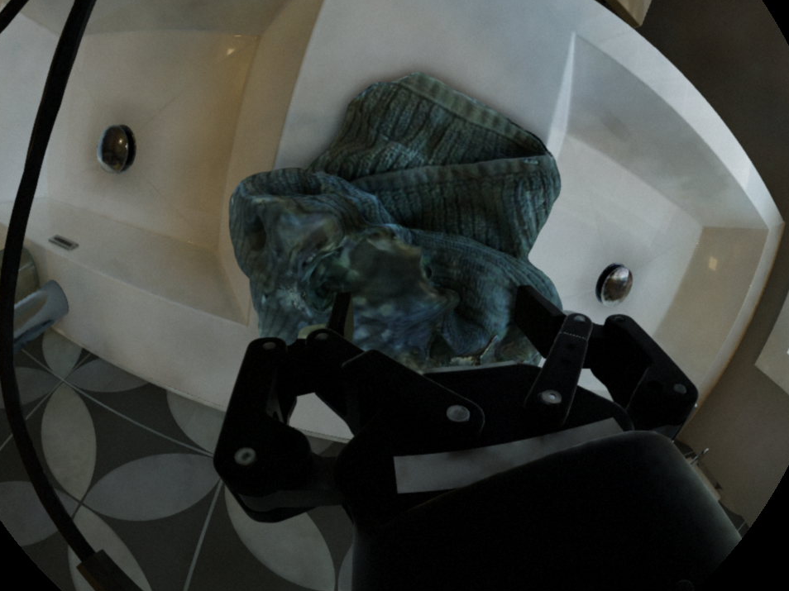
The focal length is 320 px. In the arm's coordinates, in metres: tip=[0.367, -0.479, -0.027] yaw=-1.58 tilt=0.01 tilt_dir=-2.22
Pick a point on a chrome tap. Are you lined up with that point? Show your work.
Chrome tap: at (44, 307)
Where the gripper would land: (432, 291)
Error right in the picture ~ -0.406 m
Error up in the picture ~ -0.043 m
Picture right, in the arm's axes = (cos(yaw), sin(yaw)) = (cos(-1.58), sin(-1.58)) = (-0.009, -1.000)
Picture up, in the arm's axes = (-sin(yaw), cos(yaw)) = (1.000, -0.009)
Move = error right * picture right + error up * picture up = -0.406 * (-0.009, -1.000) + (-0.043) * (1.000, -0.009) = (-0.039, 0.406) m
New position = tip + move = (0.367, -0.479) + (-0.039, 0.406) = (0.328, -0.073) m
Length of the move = sqrt((-0.039)**2 + 0.406**2) = 0.408 m
Lined up (within 0.02 m)? 0.408 >= 0.02, so no
